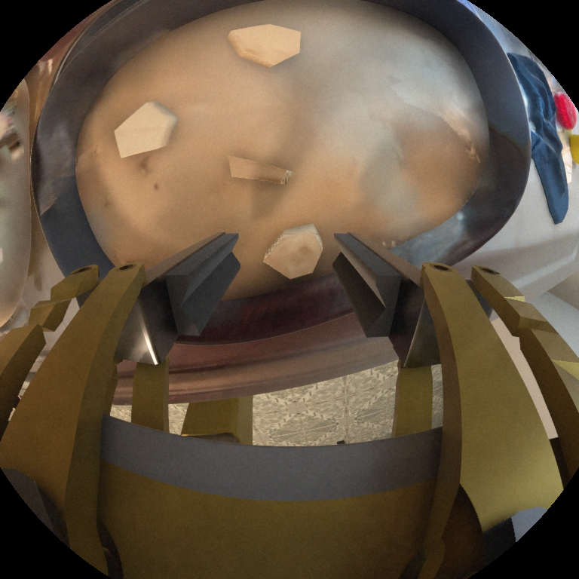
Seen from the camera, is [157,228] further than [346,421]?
No

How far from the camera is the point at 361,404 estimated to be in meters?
1.604

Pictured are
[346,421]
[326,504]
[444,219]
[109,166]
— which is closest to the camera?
[326,504]

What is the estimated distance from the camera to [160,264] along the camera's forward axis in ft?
0.221

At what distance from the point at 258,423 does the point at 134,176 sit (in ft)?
5.974

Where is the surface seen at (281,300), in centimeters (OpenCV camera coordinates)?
(-0.5, 0.7, 15.7)

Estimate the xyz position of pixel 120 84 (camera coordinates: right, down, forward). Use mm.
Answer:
(-126, -152, 92)

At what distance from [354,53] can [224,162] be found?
5.19 inches

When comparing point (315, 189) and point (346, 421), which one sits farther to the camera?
point (346, 421)

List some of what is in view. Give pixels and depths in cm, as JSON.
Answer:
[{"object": "thick hexagonal chunk", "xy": [291, 250], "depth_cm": 14.3}]

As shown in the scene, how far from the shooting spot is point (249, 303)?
0.527 feet

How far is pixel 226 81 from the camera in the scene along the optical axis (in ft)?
0.355

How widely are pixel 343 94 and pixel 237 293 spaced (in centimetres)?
16.3

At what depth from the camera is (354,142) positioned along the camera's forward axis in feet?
0.439

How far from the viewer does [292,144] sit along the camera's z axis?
0.430ft

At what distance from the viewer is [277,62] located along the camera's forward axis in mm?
96

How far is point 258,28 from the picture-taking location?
82 mm

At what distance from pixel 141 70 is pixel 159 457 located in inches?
8.45
